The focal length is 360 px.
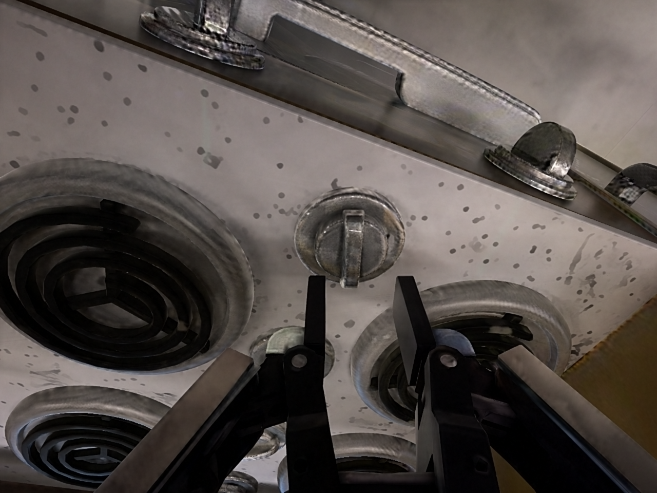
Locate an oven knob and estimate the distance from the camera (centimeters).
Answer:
(203,22), 15.1 centimeters

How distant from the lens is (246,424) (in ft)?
0.350

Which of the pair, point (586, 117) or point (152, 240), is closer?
point (152, 240)

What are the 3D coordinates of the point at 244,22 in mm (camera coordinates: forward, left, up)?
(235, 55, 145)

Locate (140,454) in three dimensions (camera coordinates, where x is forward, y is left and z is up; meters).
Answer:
(0.078, 0.040, -0.045)

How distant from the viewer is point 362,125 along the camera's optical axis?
165 mm

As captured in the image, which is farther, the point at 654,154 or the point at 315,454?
the point at 654,154

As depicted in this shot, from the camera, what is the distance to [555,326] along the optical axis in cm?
19.9

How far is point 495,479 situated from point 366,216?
108 mm

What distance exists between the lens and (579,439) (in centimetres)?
8.3

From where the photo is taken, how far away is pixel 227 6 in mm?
153

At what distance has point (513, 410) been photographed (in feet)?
0.315

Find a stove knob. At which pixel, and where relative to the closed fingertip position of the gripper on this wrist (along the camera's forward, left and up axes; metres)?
[354, 238], offset (0.007, 0.002, 0.021)

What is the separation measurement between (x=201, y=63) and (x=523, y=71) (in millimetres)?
692

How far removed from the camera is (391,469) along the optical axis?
0.283 metres

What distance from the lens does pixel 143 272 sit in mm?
164

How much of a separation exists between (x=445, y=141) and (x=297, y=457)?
0.595ft

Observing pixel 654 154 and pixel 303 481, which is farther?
pixel 654 154

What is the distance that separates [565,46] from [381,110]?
632 mm
